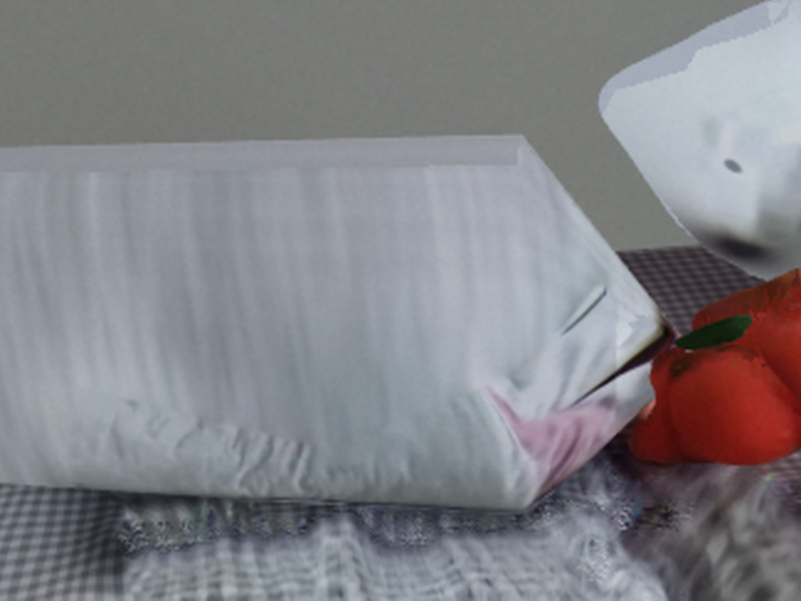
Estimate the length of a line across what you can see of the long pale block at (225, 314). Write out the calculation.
Physical span ≈ 41.2 cm
Edge pixels: (225, 142), (225, 496)
Span in pixels = 496 - 142 = 354 px
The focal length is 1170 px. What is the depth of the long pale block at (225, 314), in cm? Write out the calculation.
Distance = focal length * physical span / span in pixels = 1170 * 41.2 / 354 = 136.2 cm
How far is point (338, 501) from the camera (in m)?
1.33
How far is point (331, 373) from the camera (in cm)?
122.5
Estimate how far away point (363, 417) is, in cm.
124.2
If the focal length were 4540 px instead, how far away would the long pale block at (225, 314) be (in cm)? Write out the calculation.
Distance = focal length * physical span / span in pixels = 4540 * 41.2 / 354 = 528.4 cm
